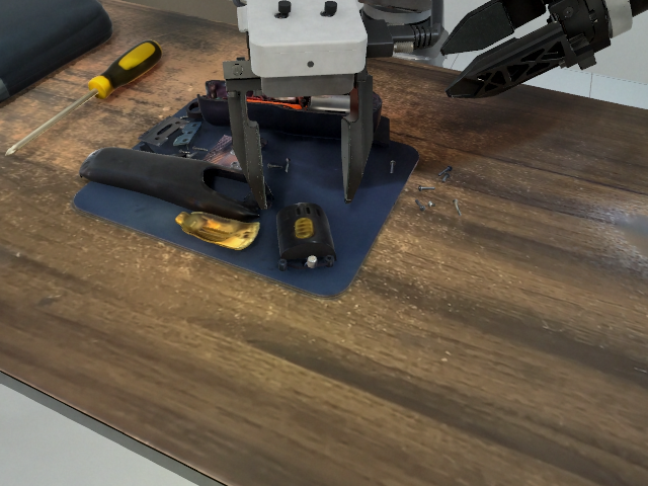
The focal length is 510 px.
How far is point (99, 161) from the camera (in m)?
0.381
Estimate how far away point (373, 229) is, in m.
0.356
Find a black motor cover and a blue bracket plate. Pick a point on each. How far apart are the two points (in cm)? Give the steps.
Black motor cover: at (307, 249), depth: about 32.0 cm
Blue bracket plate: at (189, 142), depth: about 41.9 cm
Difference across the image: about 13.4 cm
Depth difference = 41.9 - 32.0 = 9.9 cm
Total distance = sqrt(difference across the image^2 + depth difference^2) = sqrt(13.4^2 + 9.9^2) = 16.7 cm
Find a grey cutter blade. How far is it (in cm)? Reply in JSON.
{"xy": [177, 122], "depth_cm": 44.6}
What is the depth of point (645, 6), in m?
0.309
